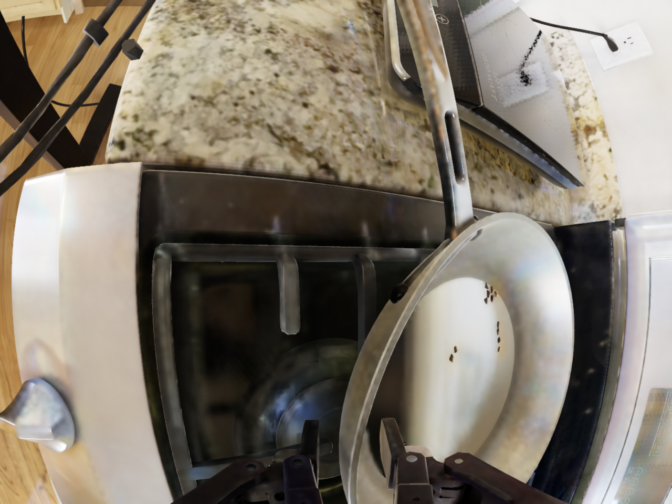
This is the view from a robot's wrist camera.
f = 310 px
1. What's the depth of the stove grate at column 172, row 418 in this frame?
about 4.9 inches
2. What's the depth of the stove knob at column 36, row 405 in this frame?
about 3.6 inches
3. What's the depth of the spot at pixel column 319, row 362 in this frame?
about 8.1 inches
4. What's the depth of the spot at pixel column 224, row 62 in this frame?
about 6.7 inches
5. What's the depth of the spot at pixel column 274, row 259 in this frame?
about 6.7 inches
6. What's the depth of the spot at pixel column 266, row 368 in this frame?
about 7.7 inches
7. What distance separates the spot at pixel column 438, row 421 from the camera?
about 8.1 inches
